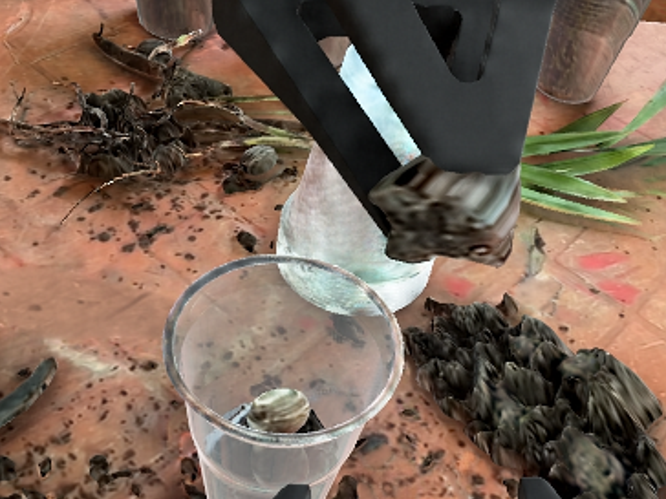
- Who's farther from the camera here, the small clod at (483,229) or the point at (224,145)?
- The point at (224,145).
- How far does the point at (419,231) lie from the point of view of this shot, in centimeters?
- Approx. 14.9 cm.
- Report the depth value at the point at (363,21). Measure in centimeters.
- Approx. 14.9 cm.
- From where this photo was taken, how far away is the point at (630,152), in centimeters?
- Approx. 46.9 cm.
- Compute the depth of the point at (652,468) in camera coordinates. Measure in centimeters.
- Approx. 35.1 cm.
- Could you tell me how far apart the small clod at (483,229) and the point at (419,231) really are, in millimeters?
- Approx. 11 mm.
